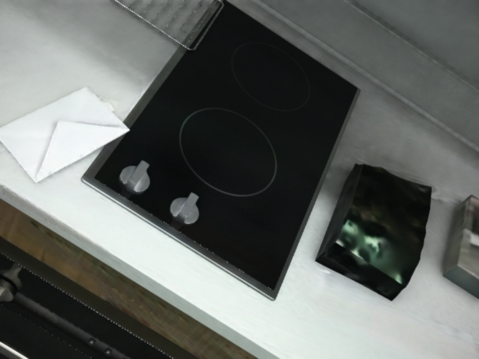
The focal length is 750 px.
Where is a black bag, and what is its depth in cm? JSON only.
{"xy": [378, 259], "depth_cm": 105.3}
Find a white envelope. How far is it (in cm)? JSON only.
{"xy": [63, 124], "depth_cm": 100.0}
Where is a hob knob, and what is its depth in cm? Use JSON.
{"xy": [138, 177], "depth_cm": 98.3}
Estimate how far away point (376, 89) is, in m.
1.360
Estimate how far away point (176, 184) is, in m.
1.034
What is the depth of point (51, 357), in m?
1.176
